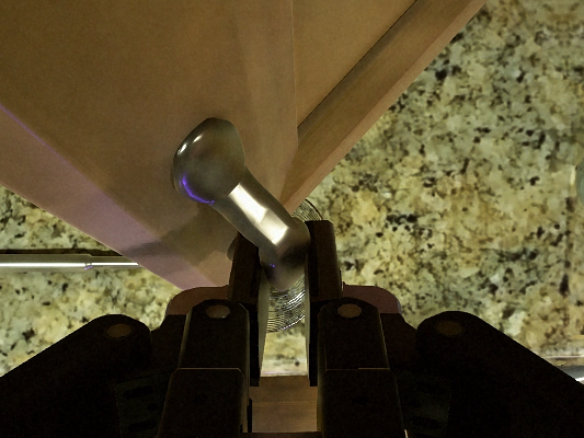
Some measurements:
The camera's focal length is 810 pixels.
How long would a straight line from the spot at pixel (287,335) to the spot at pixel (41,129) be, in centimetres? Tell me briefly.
Just about 70.2 centimeters.
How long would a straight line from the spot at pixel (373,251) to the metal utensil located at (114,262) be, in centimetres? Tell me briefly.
Just about 25.1 centimeters.
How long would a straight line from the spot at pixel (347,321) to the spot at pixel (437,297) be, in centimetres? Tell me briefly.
Just about 65.1 centimeters.
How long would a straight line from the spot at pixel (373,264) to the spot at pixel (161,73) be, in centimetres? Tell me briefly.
Just about 69.6 centimeters.
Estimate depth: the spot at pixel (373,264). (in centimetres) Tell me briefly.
Somewhere near 79.2 centimeters.
